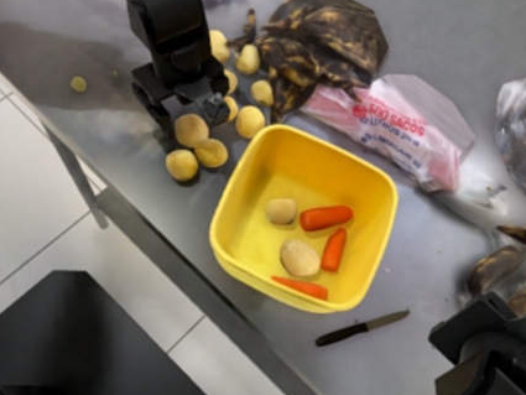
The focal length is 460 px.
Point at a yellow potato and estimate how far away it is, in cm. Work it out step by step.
Location: (191, 130)
Edge pixels: (191, 113), (191, 147)
Apparent span = 147 − 113 = 34 px
True span ≈ 4.7 cm
Distance from the camera = focal length × true span / apparent span = 460 × 4.7 / 34 = 63.6 cm
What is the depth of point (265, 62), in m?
0.716
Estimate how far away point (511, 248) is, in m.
0.688
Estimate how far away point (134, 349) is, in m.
1.252
